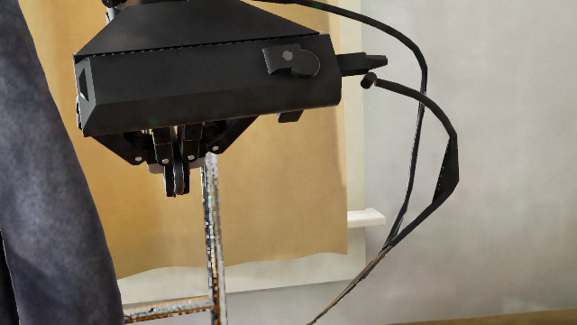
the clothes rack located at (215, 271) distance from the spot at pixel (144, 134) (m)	0.47
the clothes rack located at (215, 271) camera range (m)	0.92
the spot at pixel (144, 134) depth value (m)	0.48
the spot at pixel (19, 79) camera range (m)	0.70
